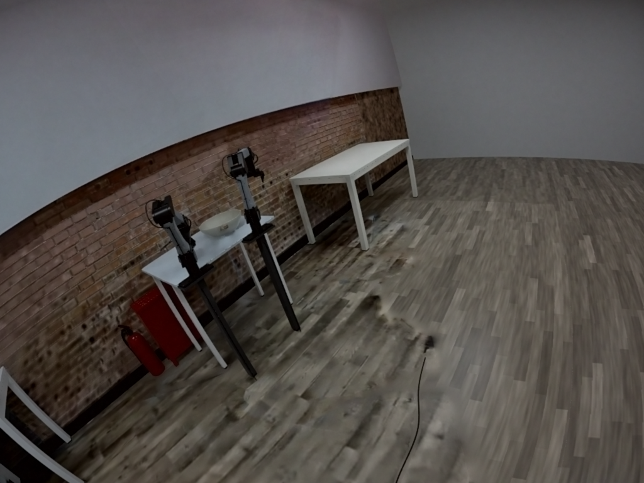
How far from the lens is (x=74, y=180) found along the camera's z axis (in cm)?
132.4

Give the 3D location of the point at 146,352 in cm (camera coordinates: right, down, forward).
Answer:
(-125.7, 79.4, 174.9)

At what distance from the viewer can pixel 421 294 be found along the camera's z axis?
198.5 cm

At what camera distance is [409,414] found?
121.1 cm

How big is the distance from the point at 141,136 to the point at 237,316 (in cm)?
157.3

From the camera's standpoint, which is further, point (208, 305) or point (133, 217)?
point (133, 217)

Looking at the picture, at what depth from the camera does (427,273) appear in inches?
85.37

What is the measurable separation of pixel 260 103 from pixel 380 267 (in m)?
1.79

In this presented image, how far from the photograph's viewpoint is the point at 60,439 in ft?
3.96

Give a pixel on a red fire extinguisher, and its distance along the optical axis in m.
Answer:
[138,348], 1.703 m

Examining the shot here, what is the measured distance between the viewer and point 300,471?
106.4cm

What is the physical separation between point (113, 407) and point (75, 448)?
0.48 metres

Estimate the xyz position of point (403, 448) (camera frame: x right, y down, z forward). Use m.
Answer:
(0.363, 0.924, 1.056)

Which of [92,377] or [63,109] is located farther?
[92,377]

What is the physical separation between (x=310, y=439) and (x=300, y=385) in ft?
1.20

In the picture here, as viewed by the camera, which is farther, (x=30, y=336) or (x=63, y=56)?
(x=30, y=336)

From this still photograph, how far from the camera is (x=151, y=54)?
1564 millimetres

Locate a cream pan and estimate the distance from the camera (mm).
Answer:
(207, 227), 1968 mm

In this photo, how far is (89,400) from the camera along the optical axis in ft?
4.83
